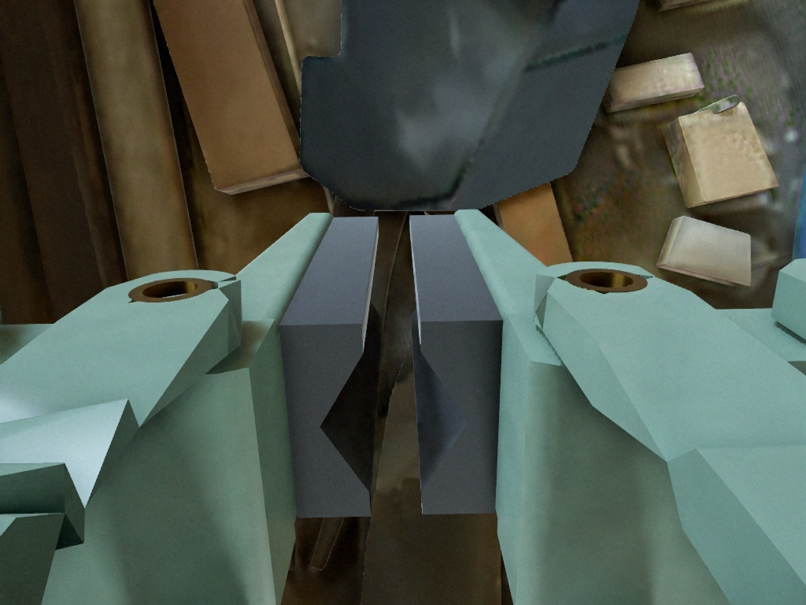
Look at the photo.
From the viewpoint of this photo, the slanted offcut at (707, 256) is 0.191 meters away.
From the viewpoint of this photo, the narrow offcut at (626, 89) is 0.191 meters away.
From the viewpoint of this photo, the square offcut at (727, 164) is 0.186 meters away.
